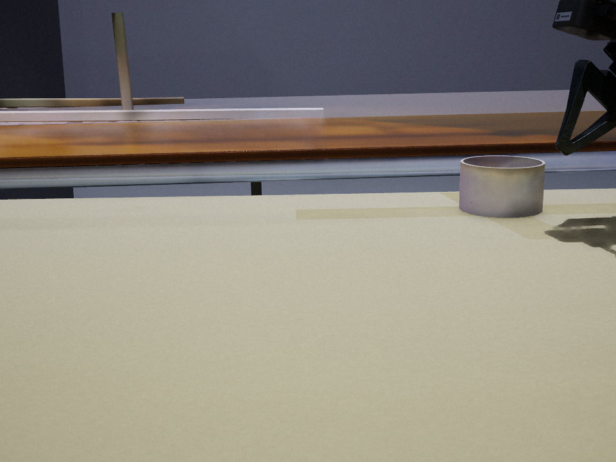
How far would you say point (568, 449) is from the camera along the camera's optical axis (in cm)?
35.4

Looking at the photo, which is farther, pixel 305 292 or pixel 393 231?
pixel 393 231

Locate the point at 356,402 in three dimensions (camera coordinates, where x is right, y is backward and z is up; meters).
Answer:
(0.024, -0.402, -0.084)

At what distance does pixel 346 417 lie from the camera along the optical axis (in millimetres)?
386

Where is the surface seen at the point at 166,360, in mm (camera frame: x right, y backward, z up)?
(-78, -456, -72)

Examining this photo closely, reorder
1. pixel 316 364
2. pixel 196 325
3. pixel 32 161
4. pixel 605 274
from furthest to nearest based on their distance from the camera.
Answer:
pixel 32 161 → pixel 605 274 → pixel 196 325 → pixel 316 364

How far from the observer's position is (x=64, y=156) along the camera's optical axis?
1287mm

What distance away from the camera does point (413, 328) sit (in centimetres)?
50.1

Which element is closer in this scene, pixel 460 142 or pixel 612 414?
pixel 612 414

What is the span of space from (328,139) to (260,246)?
738mm

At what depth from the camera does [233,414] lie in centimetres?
39.1

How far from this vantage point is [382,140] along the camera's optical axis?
1389 millimetres

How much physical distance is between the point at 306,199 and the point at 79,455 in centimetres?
55.8

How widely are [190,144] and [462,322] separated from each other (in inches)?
37.19

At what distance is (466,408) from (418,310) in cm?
14.3

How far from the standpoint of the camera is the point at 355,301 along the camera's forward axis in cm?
55.2

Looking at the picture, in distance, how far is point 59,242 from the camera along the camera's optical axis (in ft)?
2.358
